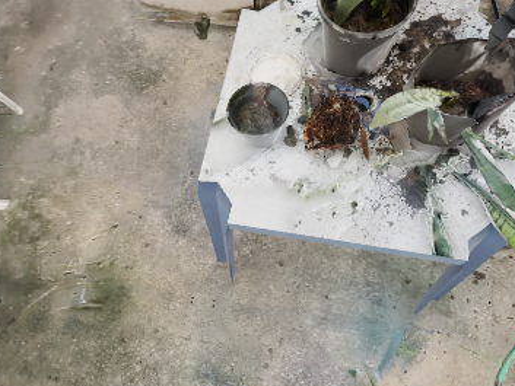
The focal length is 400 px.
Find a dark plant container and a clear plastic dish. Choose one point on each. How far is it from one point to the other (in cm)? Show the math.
Dark plant container: at (470, 75), depth ≈ 82.0 cm
Clear plastic dish: at (277, 63), depth ≈ 96.3 cm
Offset across the image ≈ 39.3 cm
Depth offset = 96.3 - 82.0 = 14.3 cm
Distance = √(offset across the image² + depth offset²) = √(39.3² + 14.3²) = 41.8 cm
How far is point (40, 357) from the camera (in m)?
1.392
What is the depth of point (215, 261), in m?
1.432
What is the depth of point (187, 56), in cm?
173.1
